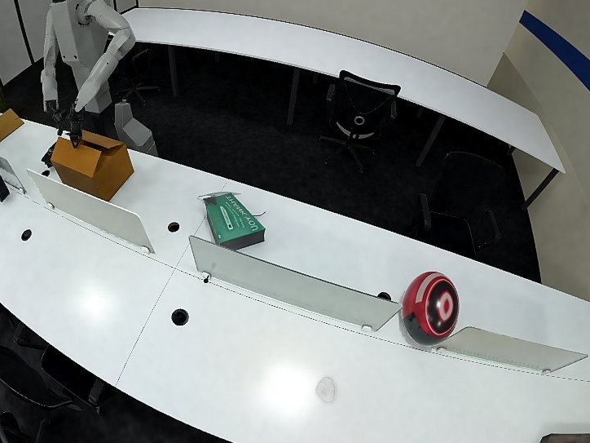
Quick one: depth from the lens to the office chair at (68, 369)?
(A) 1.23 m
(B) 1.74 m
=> (A)
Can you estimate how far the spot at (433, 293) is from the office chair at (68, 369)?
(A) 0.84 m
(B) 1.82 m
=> (B)
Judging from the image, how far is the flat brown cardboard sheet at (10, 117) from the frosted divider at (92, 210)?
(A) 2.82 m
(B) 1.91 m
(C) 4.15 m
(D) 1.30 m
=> (B)
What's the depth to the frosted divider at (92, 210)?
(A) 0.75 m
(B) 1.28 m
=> (B)
